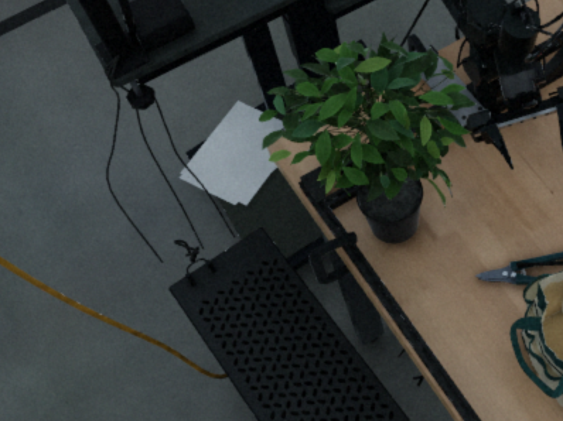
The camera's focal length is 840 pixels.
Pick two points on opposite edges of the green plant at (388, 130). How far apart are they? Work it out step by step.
Actual size ~ 24.8 cm
Edge pixels: (302, 64), (446, 175)
Size in pixels = sqrt((446 - 302)**2 + (175 - 64)**2) = 182 px
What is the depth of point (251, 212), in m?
2.408
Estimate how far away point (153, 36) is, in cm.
144.2
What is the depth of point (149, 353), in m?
2.368
